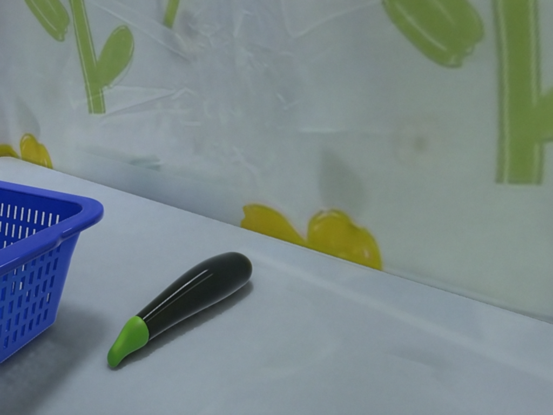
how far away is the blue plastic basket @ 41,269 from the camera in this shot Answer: 288 millimetres
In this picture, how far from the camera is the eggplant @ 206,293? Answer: 359 millimetres
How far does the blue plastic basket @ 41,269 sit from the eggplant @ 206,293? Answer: 137 millimetres
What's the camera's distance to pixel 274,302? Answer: 399 millimetres
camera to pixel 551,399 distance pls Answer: 307 millimetres
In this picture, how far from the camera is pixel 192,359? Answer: 317 millimetres
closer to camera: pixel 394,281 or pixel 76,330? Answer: Pixel 76,330
